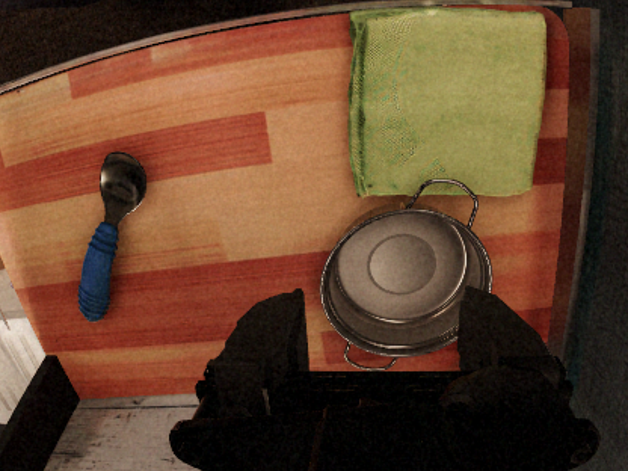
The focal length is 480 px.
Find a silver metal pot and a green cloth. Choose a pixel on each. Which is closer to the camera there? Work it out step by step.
Silver metal pot: at (370, 280), depth: about 29.9 cm
Green cloth: at (430, 120), depth: about 24.1 cm
Compare the depths: 24.1 < 29.9
Answer: green cloth
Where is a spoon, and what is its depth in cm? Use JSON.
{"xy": [95, 298], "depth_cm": 27.8}
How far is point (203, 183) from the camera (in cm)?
26.1
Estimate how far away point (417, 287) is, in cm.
30.4
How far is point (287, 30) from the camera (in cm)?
22.3
